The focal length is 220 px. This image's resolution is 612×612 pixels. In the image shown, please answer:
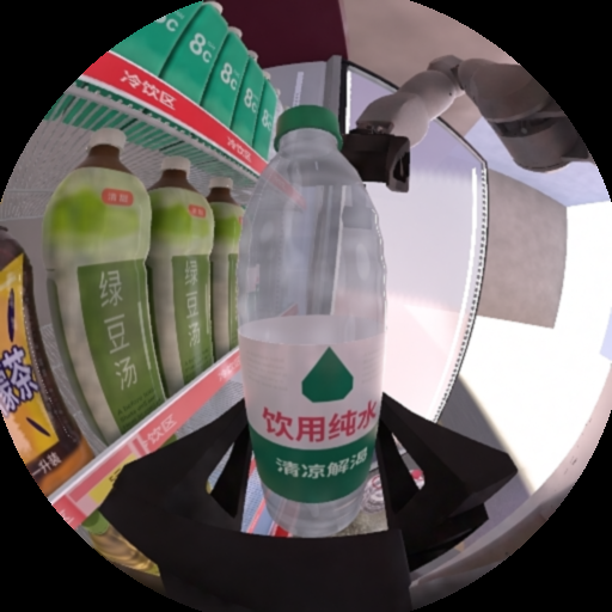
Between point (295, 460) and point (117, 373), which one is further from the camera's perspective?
point (117, 373)

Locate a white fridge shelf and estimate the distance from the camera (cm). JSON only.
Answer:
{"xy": [194, 144], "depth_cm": 13.7}

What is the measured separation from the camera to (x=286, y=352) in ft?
0.212

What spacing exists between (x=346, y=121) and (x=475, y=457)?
0.648 metres

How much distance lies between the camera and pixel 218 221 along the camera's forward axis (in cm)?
22.3

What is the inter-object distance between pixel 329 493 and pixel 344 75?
802 mm

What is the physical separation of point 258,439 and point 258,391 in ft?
0.081

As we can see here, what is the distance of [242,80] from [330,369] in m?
0.318

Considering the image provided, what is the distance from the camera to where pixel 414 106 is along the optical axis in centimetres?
24.3

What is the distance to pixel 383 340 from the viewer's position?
7.6cm

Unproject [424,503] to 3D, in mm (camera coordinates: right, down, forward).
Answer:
(35, 58, 40)

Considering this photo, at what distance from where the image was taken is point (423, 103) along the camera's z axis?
24.9 cm

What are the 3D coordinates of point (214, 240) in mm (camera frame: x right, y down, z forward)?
(-102, -73, 227)

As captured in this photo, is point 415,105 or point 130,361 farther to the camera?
point 415,105

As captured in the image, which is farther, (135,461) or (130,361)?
(130,361)

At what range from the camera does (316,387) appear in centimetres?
6.5

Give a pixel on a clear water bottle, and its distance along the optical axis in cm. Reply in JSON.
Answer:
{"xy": [303, 264], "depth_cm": 6.2}

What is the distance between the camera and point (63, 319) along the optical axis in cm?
7.5

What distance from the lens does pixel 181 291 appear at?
0.174m

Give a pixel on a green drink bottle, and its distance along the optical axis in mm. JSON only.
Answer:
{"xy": [110, 328], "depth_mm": 103}
